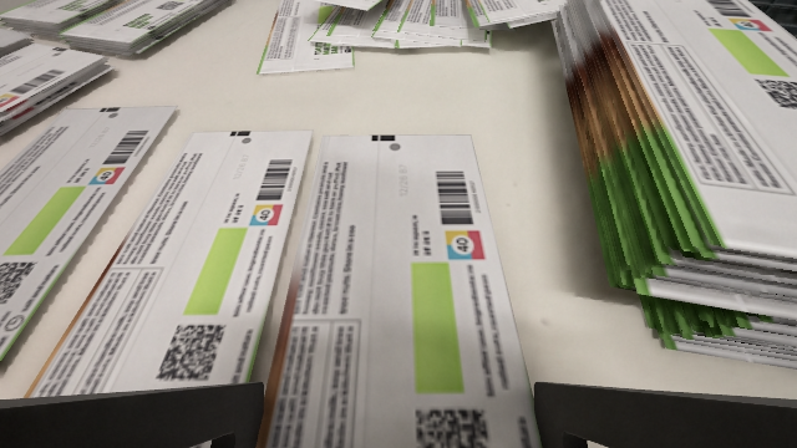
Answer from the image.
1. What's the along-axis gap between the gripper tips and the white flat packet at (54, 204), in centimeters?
6.7 cm
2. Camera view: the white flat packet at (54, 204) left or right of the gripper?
Left
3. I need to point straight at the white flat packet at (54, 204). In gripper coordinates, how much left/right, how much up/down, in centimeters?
18.0 cm left, 6.7 cm up
